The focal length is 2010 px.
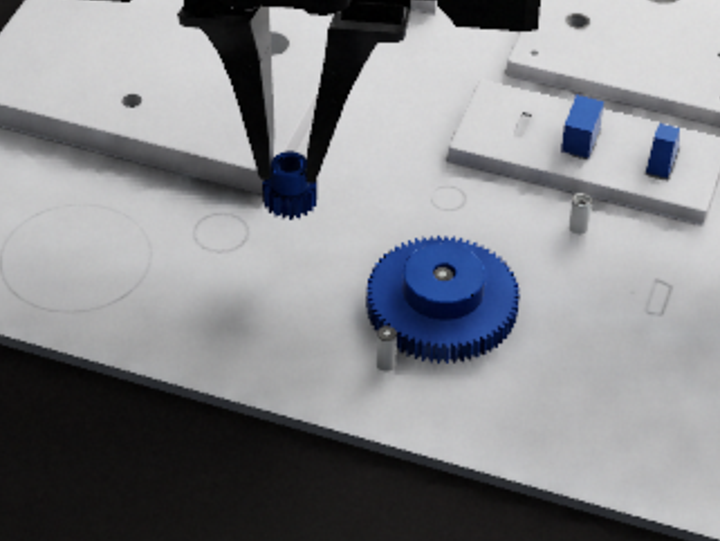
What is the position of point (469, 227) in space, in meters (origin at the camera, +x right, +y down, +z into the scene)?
(0.047, -0.018, 0.860)

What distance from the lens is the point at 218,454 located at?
78.1 centimetres

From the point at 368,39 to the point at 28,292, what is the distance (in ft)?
0.60

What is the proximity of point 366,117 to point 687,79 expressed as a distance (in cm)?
14.9

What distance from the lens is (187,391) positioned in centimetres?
79.8

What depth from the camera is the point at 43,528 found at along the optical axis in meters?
0.76

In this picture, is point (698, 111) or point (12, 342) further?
point (698, 111)

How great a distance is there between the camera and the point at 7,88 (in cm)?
89.6

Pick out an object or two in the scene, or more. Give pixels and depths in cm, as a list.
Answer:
- blue large disc [431,315]: 80.9 cm

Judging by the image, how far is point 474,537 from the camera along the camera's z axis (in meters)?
0.76

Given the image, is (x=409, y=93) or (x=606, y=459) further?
(x=409, y=93)

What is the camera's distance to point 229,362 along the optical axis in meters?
0.81

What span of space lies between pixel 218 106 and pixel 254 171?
0.04 metres

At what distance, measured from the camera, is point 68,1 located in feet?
3.08

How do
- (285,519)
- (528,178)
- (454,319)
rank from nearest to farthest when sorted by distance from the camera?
(285,519), (454,319), (528,178)

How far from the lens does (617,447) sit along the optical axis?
0.78 metres

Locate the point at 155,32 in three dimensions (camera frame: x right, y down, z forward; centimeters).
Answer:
(-9.4, -11.0, 92.4)

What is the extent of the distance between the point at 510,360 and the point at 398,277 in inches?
2.30
